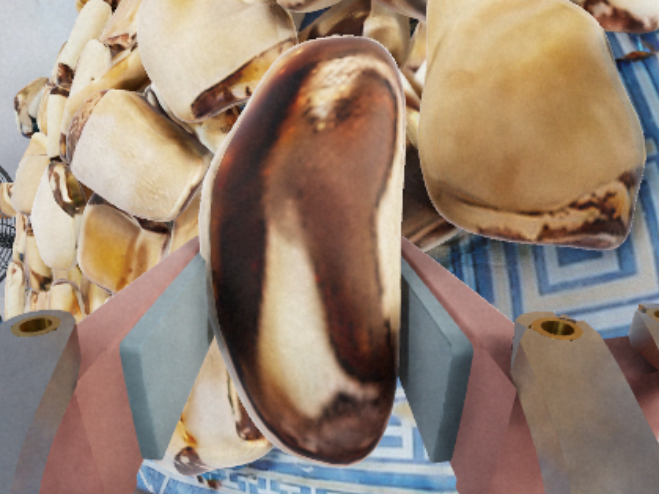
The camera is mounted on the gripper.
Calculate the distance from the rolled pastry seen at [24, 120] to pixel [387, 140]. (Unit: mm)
851 millimeters
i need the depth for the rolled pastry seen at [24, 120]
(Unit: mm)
656 millimeters
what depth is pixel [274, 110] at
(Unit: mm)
82 millimeters
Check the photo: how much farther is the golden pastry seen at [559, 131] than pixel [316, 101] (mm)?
82 millimeters
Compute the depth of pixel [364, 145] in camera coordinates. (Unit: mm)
72 millimeters
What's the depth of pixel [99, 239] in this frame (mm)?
380 millimeters
